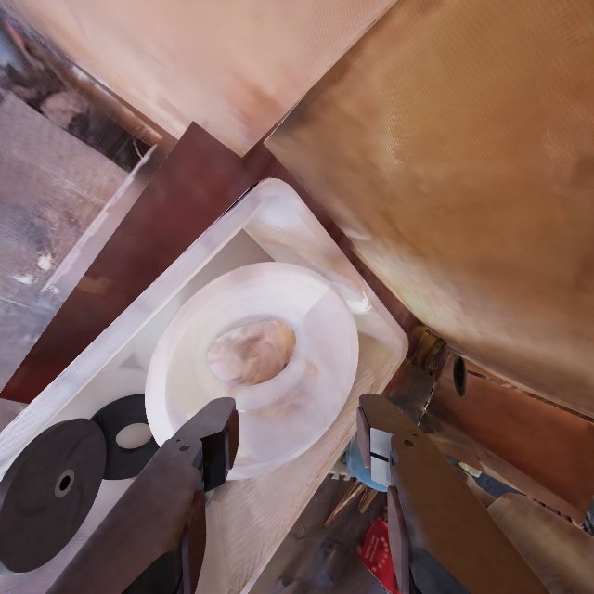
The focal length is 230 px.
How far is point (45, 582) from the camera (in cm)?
26.0
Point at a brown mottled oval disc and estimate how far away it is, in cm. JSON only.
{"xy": [275, 350], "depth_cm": 46.7}
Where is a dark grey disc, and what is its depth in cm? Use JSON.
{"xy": [66, 488], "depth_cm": 29.4}
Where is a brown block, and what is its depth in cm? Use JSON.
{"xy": [435, 348], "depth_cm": 95.6}
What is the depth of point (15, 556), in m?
0.233
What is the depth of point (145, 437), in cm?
40.9
